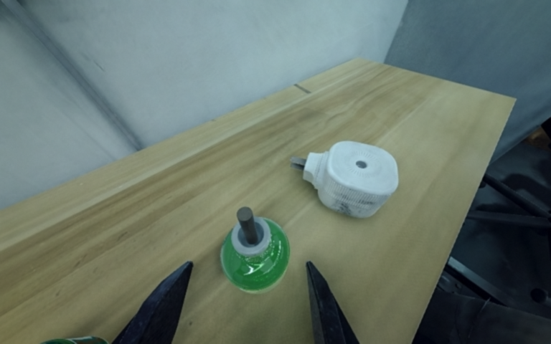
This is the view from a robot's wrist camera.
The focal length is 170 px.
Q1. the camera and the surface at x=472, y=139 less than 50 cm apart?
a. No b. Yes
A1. b. Yes

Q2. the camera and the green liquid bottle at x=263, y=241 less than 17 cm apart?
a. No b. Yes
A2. b. Yes

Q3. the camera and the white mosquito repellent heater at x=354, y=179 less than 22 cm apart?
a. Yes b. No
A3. a. Yes

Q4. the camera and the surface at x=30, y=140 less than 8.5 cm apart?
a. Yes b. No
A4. b. No

